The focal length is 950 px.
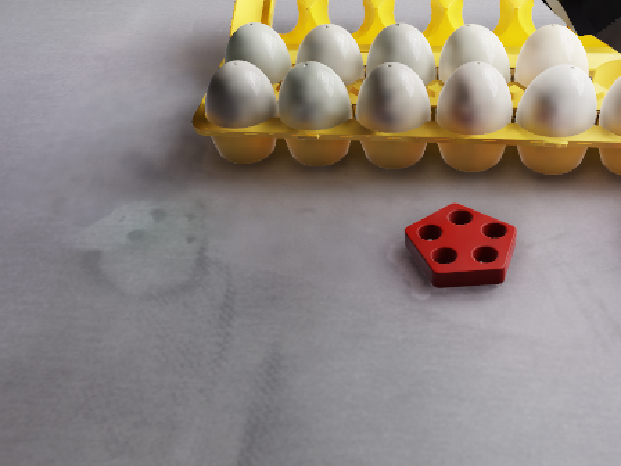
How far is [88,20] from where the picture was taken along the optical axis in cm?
71.5

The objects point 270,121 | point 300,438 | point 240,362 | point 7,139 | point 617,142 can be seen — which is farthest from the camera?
point 7,139

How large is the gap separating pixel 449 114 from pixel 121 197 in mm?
186

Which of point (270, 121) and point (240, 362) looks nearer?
point (240, 362)

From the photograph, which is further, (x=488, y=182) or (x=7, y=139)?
(x=7, y=139)

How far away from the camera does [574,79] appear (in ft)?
1.589

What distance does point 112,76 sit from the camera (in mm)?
642

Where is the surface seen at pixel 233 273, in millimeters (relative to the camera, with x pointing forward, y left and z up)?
(470, 38, -20)

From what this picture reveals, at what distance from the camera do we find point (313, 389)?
0.406 m

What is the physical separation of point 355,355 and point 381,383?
0.020 metres

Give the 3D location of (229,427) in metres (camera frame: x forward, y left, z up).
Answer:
(0.394, 0.034, -0.081)

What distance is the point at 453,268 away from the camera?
1.459 feet

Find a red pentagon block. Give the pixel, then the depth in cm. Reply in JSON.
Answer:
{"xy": [445, 240], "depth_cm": 46.1}

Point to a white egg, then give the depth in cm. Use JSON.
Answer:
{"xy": [255, 101], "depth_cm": 51.8}

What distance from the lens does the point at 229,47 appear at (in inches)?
21.97

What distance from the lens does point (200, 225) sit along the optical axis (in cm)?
50.4

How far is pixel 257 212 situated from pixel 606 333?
0.628ft

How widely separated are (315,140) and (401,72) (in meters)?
0.059

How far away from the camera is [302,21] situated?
619 millimetres
